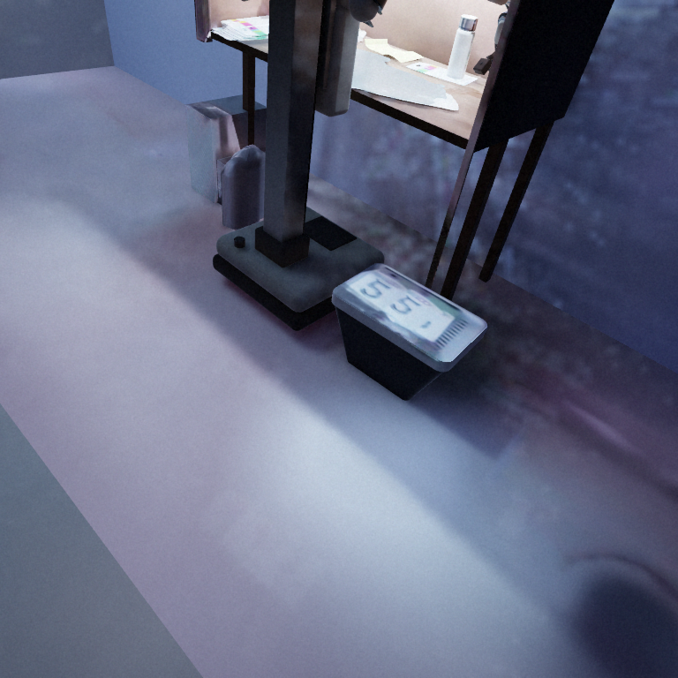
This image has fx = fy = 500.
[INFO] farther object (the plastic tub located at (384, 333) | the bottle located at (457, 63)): The bottle.
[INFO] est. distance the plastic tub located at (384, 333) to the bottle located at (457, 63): 3 ft.
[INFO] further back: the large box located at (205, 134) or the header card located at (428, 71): The large box.
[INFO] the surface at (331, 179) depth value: 9 ft.
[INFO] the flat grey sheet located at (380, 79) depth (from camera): 5 ft.
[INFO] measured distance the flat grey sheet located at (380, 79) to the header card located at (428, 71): 1 ft.
